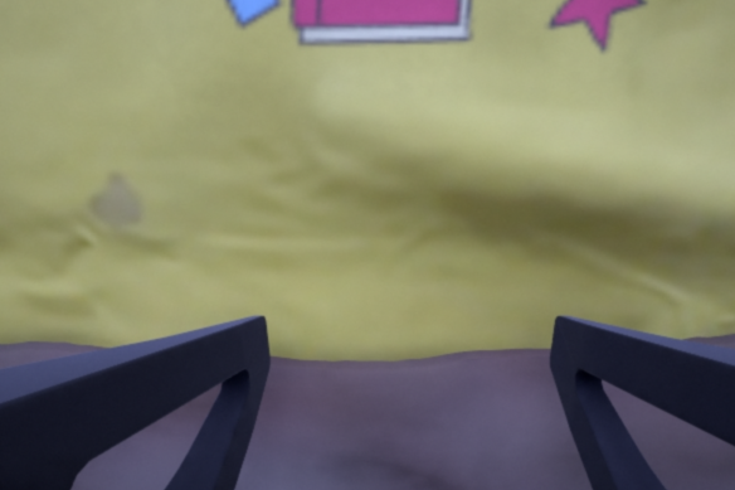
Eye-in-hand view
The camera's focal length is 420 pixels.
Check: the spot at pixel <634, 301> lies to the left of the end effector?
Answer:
no
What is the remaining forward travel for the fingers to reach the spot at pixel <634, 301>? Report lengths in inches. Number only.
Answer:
1.4
